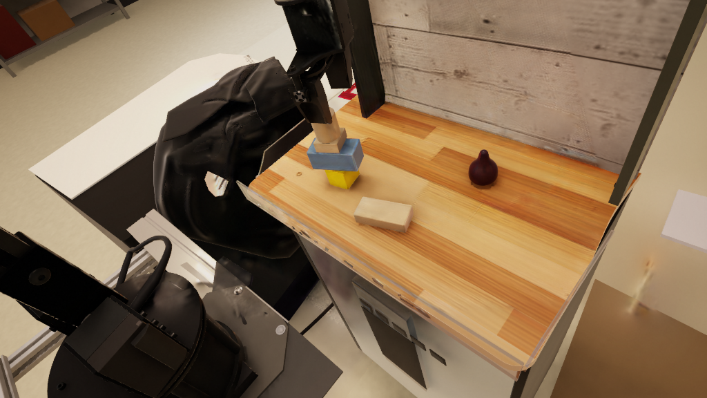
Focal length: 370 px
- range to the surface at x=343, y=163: 44 centimetres
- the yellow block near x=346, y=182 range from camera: 46 centimetres
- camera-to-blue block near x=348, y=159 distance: 44 centimetres
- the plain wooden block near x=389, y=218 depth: 41 centimetres
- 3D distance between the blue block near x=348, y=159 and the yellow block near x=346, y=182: 4 centimetres
